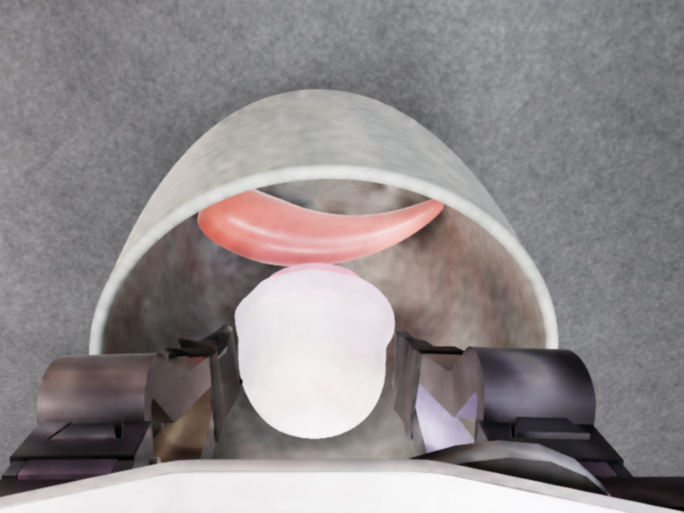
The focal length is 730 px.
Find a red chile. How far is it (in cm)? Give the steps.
Position in the image: (270, 240)
Opposite edges: (197, 223), (410, 235)
Size in pixels = sqrt((410 - 197)**2 + (235 - 223)**2) = 213 px
Physical size ~ 6.5 cm
Depth = focal length * physical size / size in pixels = 730 * 6.5 / 213 = 22.3 cm
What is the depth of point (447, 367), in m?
0.151
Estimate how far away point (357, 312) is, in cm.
19.9
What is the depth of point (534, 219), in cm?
25.7
